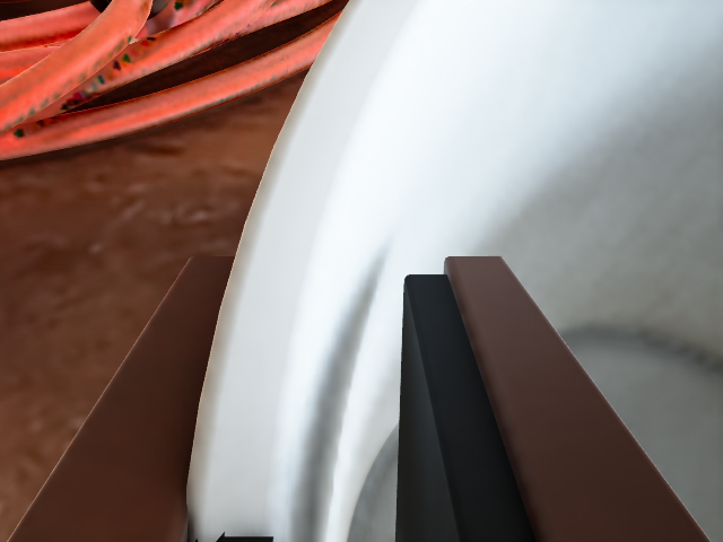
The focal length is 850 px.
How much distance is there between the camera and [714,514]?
6.12 inches

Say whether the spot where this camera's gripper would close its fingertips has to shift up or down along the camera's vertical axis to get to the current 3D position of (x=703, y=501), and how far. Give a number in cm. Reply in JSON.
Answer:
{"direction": "down", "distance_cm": 3.1}

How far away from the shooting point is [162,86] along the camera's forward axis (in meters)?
0.207

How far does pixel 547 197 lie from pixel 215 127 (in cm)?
11.4

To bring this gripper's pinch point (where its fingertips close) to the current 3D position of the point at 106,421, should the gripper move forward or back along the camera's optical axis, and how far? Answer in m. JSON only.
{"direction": "back", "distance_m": 0.025}

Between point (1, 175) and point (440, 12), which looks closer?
point (440, 12)

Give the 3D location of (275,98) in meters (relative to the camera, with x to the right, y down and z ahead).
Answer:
(-0.021, -0.042, 0.209)

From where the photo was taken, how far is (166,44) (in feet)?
0.618

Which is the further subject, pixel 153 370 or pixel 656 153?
pixel 656 153

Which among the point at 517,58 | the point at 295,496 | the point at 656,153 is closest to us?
the point at 295,496

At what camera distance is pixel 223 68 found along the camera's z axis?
211 mm

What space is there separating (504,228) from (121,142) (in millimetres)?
119

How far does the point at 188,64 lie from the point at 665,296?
12.6 centimetres

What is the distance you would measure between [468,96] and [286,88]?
15.1 cm

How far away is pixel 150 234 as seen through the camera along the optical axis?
191mm

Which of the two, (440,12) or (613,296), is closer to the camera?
(440,12)

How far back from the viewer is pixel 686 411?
16.2 cm

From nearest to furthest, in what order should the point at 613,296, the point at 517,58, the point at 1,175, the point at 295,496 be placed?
the point at 295,496
the point at 517,58
the point at 613,296
the point at 1,175

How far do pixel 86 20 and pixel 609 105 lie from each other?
0.483 feet

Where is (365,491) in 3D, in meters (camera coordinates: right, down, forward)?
(0.001, 0.039, 0.148)

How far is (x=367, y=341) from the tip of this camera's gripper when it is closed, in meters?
0.011

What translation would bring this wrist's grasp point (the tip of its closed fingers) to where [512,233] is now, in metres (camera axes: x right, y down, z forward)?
(0.021, -0.017, 0.048)

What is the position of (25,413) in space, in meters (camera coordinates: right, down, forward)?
(-0.068, 0.029, 0.173)

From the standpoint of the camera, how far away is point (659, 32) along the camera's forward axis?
0.087 metres

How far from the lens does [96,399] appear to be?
0.176m

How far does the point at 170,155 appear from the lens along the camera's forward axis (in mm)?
200
